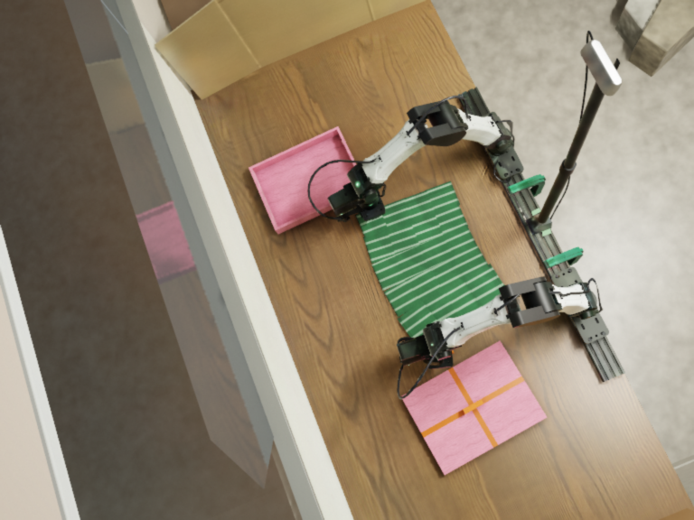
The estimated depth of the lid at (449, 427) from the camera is 1.76 m.
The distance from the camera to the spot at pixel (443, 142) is 1.57 m.
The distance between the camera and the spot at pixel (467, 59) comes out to 2.83 m.
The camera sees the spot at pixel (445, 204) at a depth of 1.92 m.
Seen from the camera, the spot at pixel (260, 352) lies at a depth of 1.51 m.
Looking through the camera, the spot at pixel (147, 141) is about 1.47 m away.
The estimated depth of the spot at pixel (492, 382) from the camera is 1.77 m.
